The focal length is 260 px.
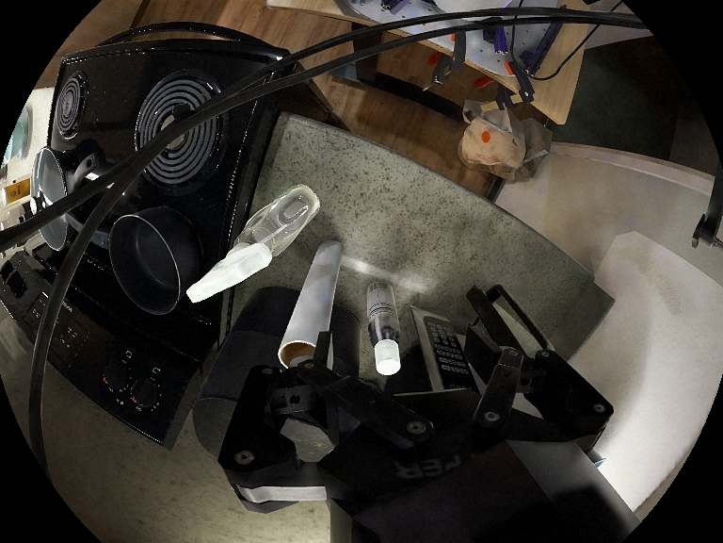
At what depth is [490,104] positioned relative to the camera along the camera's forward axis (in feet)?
1.66

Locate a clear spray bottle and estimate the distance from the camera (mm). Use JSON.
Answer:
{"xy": [292, 209], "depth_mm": 316}

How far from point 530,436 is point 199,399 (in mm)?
366

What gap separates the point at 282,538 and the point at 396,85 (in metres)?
1.48

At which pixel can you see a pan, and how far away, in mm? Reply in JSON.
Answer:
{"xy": [88, 169], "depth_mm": 246}

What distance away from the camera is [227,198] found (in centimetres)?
38.7

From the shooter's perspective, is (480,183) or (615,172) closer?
(615,172)

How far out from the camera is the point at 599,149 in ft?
1.82

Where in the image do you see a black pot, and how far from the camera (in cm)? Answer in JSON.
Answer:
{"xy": [141, 267], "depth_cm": 41.5}

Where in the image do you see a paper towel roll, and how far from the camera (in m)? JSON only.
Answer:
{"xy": [312, 306], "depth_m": 0.279}

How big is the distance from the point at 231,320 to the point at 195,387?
0.20 meters

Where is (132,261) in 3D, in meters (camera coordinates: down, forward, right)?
(-0.021, 0.390, -0.477)

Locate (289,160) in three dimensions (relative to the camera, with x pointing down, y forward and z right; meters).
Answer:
(-0.193, 0.411, -0.125)

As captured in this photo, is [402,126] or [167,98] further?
[402,126]

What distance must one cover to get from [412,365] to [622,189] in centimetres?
79.4

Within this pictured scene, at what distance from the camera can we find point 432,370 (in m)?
0.36

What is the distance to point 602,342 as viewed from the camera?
0.44 m

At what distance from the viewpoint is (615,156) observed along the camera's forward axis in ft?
1.56

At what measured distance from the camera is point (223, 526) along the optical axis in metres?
0.26

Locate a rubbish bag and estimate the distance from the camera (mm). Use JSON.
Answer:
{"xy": [499, 130], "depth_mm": 795}

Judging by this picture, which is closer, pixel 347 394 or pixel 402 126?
pixel 347 394

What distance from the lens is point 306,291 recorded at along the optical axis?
0.31 m
